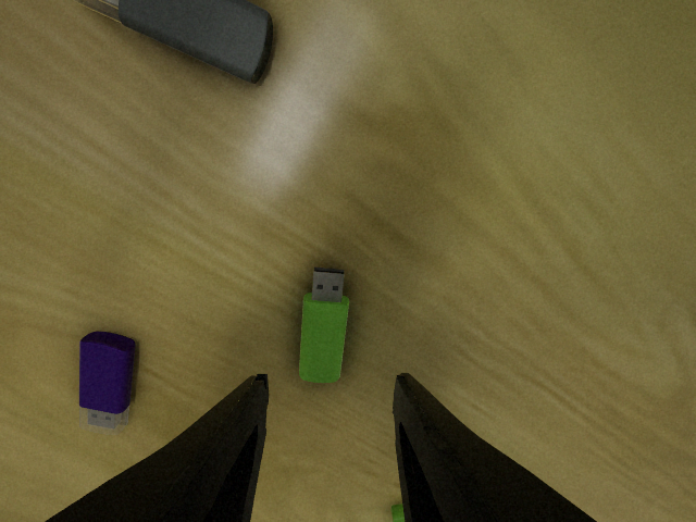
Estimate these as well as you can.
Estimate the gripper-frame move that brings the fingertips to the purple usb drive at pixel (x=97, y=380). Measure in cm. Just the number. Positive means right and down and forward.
(-10.2, 2.2, 3.0)

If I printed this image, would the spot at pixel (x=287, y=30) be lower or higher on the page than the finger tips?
higher

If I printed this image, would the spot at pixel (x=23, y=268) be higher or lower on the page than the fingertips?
higher

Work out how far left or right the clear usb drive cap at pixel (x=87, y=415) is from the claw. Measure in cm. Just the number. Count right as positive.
-11.3

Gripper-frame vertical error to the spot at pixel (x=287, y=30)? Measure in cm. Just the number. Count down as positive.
-10.5

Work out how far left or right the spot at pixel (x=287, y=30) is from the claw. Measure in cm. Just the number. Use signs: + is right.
-1.2

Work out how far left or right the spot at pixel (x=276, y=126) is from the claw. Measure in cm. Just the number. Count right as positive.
-1.8

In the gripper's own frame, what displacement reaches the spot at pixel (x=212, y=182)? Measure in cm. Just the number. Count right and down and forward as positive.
(-4.3, -6.0, 3.9)

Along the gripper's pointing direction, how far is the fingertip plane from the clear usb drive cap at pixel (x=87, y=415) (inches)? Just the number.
1.2

